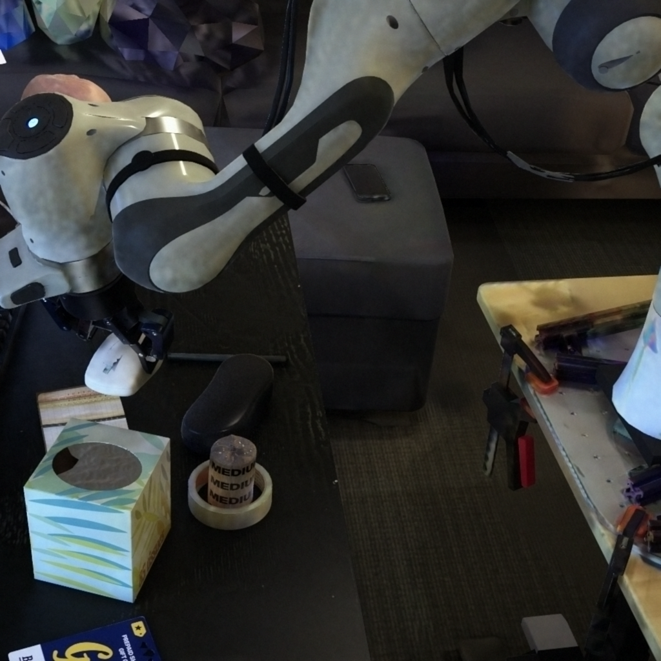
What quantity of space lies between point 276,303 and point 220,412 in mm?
312

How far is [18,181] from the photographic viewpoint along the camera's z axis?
91.9 cm

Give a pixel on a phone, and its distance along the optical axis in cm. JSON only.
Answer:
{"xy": [356, 177], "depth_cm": 254.2}

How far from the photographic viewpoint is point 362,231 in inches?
93.14

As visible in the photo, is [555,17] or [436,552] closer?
[555,17]

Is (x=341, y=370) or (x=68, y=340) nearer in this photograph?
(x=68, y=340)

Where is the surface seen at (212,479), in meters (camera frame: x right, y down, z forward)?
(-0.129, 0.163, 1.243)

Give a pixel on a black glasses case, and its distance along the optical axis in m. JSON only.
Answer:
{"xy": [217, 414], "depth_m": 1.332}

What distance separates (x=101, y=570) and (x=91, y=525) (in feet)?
0.20

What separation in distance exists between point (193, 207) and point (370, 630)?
1350 mm

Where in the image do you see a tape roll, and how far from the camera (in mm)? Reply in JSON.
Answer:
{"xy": [223, 516], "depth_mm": 1232}

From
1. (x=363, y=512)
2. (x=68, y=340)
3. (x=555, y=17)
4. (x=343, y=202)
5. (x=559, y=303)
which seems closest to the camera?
(x=555, y=17)

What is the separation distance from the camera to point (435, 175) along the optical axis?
3.05 m

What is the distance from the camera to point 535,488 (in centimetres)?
240.1

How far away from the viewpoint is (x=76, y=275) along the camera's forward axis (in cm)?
101.4

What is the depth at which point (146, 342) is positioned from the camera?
1157mm

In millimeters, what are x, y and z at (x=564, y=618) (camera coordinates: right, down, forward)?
(435, 535, 2117)

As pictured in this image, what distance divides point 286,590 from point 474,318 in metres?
1.80

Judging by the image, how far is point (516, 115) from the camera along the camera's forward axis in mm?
2978

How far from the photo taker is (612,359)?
148.8cm

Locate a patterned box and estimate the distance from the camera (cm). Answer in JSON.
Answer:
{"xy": [104, 521], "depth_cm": 109.4}
